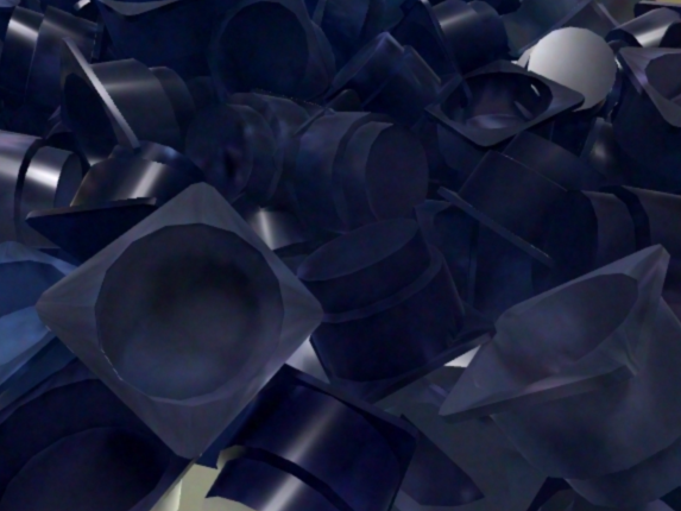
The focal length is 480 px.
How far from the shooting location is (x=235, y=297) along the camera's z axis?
123mm

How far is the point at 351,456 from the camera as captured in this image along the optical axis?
0.342 ft

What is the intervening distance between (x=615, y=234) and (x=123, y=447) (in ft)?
0.434

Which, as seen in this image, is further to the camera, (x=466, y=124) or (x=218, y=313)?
(x=466, y=124)

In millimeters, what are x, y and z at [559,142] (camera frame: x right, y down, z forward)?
(86, -45, 187)

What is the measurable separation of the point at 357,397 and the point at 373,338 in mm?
15

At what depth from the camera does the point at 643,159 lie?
0.140 m

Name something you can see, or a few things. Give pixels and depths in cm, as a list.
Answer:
- hollow flanged cylinder [191,273]: 12.0 cm

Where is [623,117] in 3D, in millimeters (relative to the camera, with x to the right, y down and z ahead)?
(86, -42, 145)

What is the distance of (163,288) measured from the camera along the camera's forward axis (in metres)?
0.116

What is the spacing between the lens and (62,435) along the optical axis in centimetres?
12.4

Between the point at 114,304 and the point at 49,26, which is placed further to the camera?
the point at 49,26

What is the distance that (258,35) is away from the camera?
0.620ft

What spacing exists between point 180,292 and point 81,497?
0.051 m

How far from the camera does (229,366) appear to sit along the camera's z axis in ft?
0.390

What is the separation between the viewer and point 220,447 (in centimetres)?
14.1

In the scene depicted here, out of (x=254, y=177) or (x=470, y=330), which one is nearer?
(x=470, y=330)
